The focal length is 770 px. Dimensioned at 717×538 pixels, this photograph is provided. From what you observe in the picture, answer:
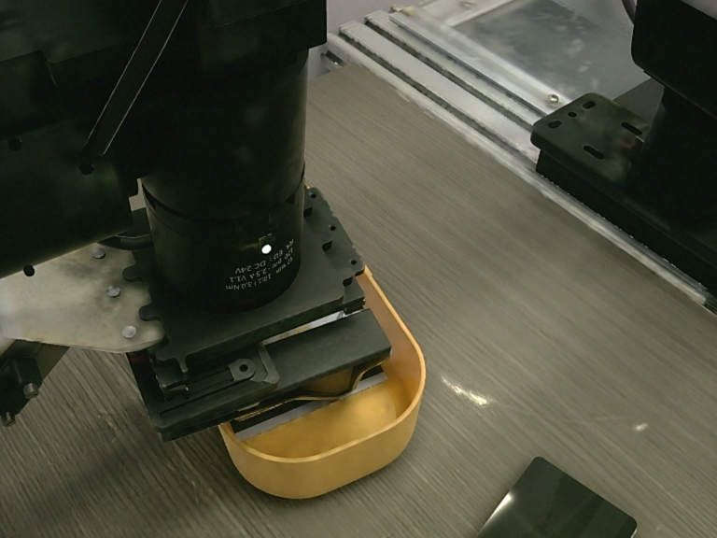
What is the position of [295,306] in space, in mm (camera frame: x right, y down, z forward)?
(-24, 15, 295)

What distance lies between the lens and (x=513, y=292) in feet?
1.486

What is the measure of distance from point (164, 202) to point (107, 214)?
1.36 inches

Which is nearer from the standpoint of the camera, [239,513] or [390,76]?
[239,513]

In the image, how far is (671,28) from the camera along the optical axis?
37.5cm

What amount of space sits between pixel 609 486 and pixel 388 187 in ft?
0.779

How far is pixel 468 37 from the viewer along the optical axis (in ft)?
2.078

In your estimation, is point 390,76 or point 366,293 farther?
point 390,76

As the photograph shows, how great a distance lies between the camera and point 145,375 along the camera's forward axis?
0.294 m

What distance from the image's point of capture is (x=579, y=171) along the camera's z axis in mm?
494

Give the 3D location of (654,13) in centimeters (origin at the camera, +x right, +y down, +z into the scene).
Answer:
(14.7, -12.7, 38.0)

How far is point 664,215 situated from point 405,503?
23.5cm

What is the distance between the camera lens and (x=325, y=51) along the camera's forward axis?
659 mm

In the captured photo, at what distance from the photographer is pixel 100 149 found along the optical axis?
0.624 feet

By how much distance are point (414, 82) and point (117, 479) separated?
0.381m

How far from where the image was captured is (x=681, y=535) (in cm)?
35.5

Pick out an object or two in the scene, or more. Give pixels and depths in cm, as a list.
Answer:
- yellow oval tray (369, 444): 34.0 cm

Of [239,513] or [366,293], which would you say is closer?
[239,513]
